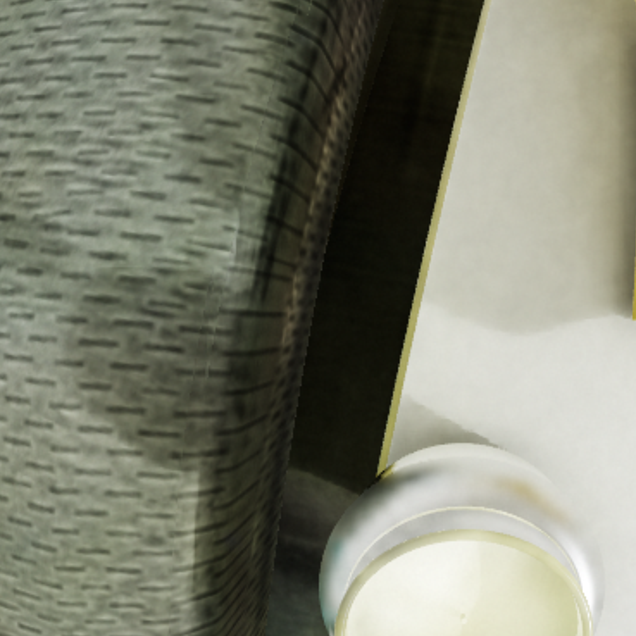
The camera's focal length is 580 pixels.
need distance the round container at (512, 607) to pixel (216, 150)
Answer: 20.9 centimeters
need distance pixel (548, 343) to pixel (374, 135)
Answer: 50.8 centimeters
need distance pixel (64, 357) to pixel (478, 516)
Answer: 18.8 centimeters
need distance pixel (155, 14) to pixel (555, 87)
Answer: 19.4 centimeters
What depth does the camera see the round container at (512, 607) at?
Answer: 12.7 centimeters
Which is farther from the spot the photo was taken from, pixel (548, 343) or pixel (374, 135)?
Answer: pixel (374, 135)
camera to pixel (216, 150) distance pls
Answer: 24.5 centimeters
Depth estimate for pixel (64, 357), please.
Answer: 23.8 centimeters
